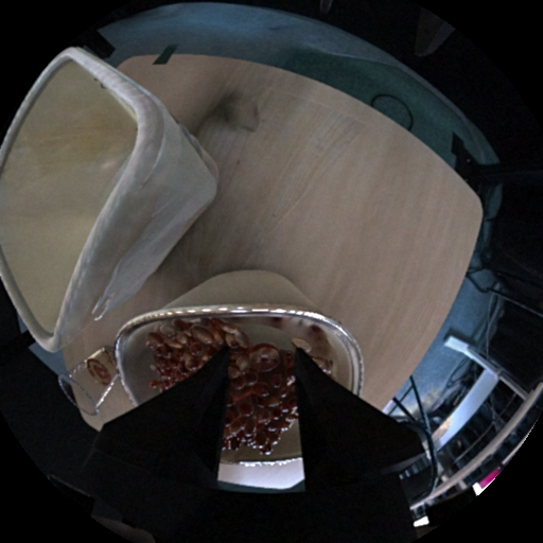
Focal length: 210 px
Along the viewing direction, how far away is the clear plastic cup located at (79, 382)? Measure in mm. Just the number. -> 145
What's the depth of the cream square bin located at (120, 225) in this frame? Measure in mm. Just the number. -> 65
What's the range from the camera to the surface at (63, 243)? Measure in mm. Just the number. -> 125
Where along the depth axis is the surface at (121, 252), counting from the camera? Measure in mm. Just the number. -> 86
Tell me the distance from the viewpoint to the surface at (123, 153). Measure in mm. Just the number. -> 167
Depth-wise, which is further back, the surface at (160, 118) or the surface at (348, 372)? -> surface at (348, 372)
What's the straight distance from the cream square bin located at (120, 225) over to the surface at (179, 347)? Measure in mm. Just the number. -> 77
